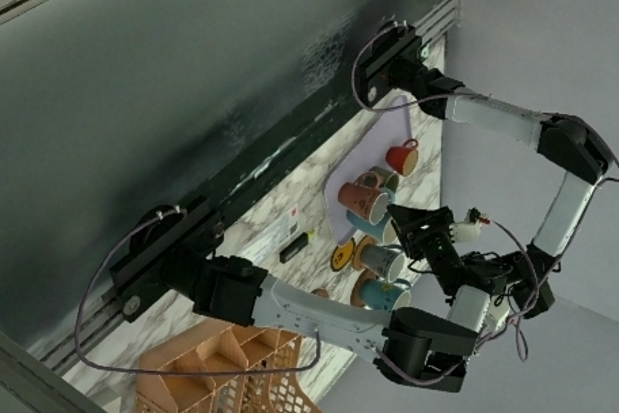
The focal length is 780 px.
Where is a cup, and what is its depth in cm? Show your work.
Pixel: (352, 199)
Endpoints: (354, 213), (379, 176)
Apparent size = sqrt((379 - 354)^2 + (213 - 176)^2) = 45 px
True size: about 8.9 cm
Distance = focal length * true size / apparent size = 780 * 8.9 / 45 = 154.3 cm
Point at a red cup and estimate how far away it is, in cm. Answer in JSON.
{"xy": [403, 156], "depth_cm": 168.4}
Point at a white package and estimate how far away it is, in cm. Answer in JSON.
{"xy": [291, 226], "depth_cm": 146.7}
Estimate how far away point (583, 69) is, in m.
1.695
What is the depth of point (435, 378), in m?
1.110
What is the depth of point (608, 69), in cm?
166.1
